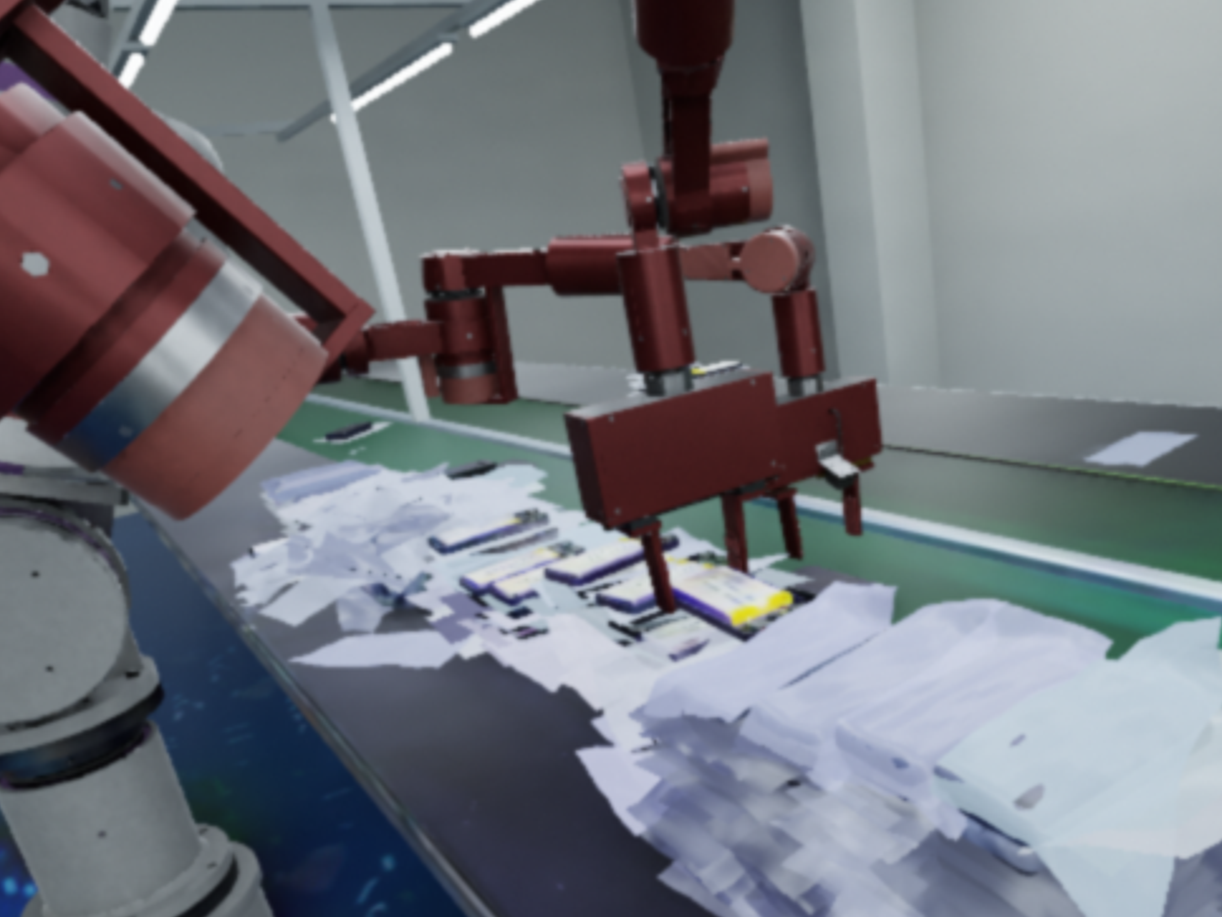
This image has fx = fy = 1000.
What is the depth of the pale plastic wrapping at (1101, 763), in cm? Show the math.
Actual size ≈ 9.7 cm
Opposite edges: (977, 728), (1178, 786)
Apparent size = √((1178 − 977)² + (786 − 728)²) = 209 px
Depth = focal length × actual size ÷ apparent size = 1000 × 9.7 ÷ 209 = 46.4 cm
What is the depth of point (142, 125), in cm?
32.5
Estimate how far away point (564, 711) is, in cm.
94.0
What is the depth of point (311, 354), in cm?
35.5
